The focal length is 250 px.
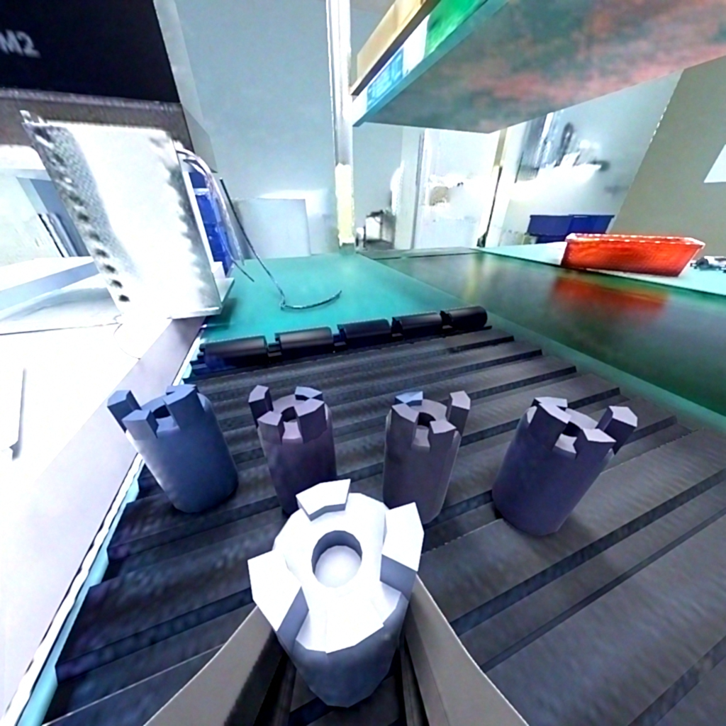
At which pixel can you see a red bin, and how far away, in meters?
(656, 258), 0.569 meters

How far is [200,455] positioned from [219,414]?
0.079 meters

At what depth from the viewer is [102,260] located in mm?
259

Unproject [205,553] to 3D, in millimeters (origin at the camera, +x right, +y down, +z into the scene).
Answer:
(-66, 79, 106)

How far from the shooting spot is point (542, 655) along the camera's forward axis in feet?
0.267

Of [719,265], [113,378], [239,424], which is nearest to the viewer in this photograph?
[239,424]

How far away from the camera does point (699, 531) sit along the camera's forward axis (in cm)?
11.2

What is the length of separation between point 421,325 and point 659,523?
8.30 inches

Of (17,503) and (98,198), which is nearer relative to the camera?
(17,503)

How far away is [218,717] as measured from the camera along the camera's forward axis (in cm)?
3.3

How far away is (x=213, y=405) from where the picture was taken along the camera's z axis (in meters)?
0.186

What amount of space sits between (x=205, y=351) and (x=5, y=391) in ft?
0.359

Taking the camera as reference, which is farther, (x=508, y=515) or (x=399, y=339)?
(x=399, y=339)

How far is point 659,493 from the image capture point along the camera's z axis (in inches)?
5.01

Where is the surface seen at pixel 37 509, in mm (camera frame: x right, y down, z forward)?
(-162, 73, 126)

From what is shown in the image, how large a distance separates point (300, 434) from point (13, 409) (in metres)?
0.191

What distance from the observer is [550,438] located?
8.7cm

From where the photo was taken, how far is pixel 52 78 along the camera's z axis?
0.204 meters
